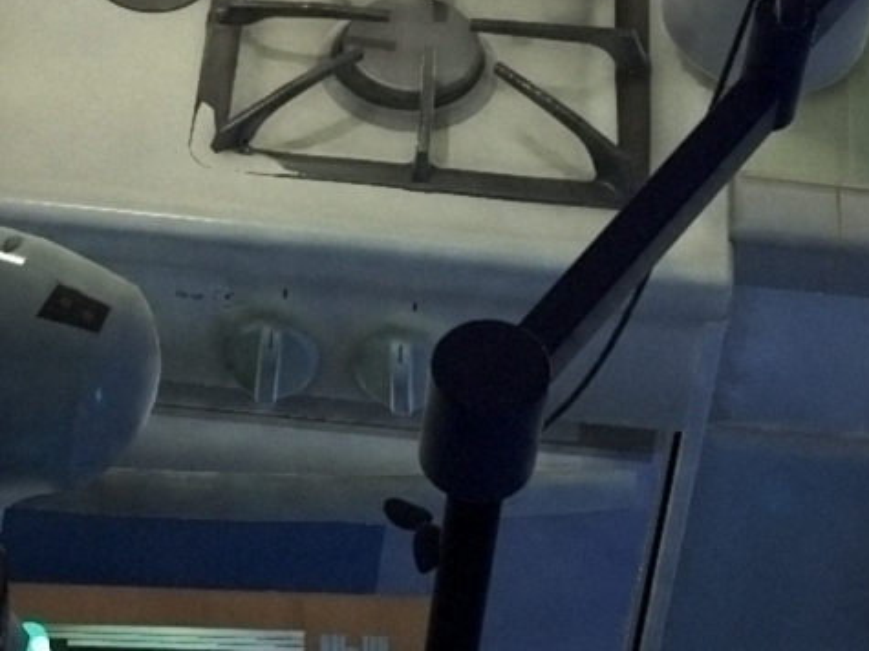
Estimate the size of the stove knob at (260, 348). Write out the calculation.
Actual span ≈ 5.4 cm
Edges: (237, 325), (301, 389)
Apparent span = √((301 − 237)² + (389 − 325)²) = 91 px
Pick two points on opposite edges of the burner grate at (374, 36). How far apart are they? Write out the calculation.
Actual span ≈ 26.6 cm
Edges: (205, 20), (652, 64)
Apparent span = √((652 − 205)² + (64 − 20)²) = 449 px
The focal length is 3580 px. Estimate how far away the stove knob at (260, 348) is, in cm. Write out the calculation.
Distance = focal length × actual span ÷ apparent span = 3580 × 5.4 ÷ 91 = 212.4 cm
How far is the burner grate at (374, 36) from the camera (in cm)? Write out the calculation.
Distance = focal length × actual span ÷ apparent span = 3580 × 26.6 ÷ 449 = 212.1 cm
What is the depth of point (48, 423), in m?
1.53
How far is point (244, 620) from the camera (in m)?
1.96
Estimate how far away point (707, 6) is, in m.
2.07
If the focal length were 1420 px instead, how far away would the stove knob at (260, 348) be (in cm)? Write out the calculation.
Distance = focal length × actual span ÷ apparent span = 1420 × 5.4 ÷ 91 = 84.3 cm
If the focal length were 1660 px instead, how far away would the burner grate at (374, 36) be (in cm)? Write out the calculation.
Distance = focal length × actual span ÷ apparent span = 1660 × 26.6 ÷ 449 = 98.3 cm
